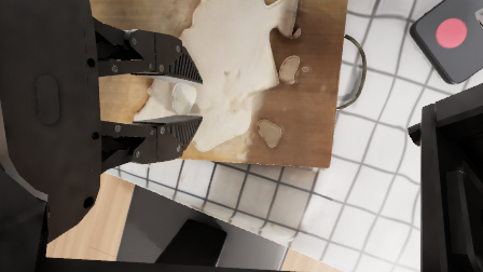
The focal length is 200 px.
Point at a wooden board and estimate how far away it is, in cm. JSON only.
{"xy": [302, 130], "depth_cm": 20.9}
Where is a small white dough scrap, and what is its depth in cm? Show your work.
Location: (183, 93)
Edge pixels: (184, 83), (184, 115)
Span in pixels = 115 − 83 = 32 px
True span ≈ 3.1 cm
Distance from the camera = focal length × true span / span in pixels = 200 × 3.1 / 32 = 19.4 cm
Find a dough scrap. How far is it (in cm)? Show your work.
Location: (268, 133)
Edge pixels: (258, 121), (279, 141)
Span in pixels = √((279 − 258)² + (141 − 121)²) = 29 px
True span ≈ 2.9 cm
Distance from the camera = focal length × true span / span in pixels = 200 × 2.9 / 29 = 20.0 cm
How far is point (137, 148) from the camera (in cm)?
11.3
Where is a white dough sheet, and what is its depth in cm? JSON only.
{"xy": [233, 42], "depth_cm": 19.9}
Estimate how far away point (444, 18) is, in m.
0.190
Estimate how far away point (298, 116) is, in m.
0.208
